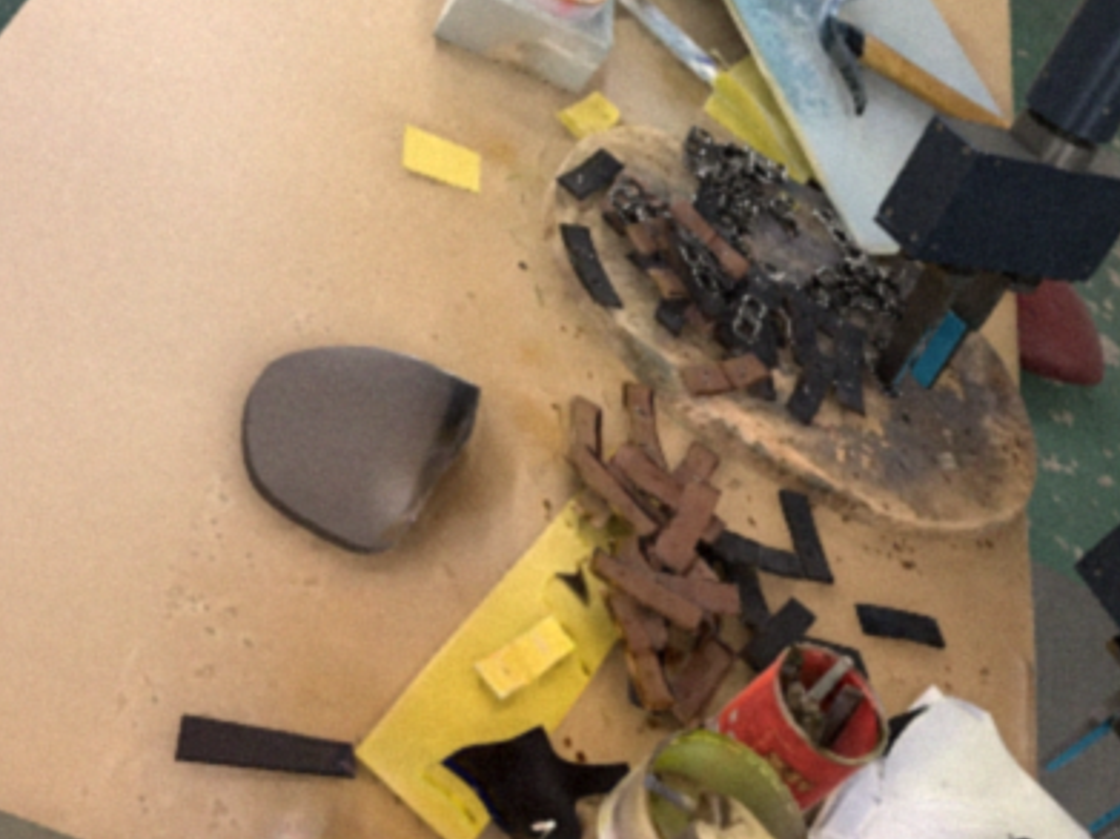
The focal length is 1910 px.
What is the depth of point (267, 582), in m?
0.892
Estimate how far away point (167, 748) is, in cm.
80.7
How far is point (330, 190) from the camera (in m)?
1.103
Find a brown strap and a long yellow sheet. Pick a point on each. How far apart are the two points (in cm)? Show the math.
Brown strap: at (614, 496), depth: about 102.1 cm
Long yellow sheet: at (548, 571), depth: about 98.2 cm
Difference across the image: about 5.2 cm
Depth difference = 102.1 - 98.2 = 3.9 cm
Total distance = sqrt(difference across the image^2 + depth difference^2) = sqrt(5.2^2 + 3.9^2) = 6.5 cm
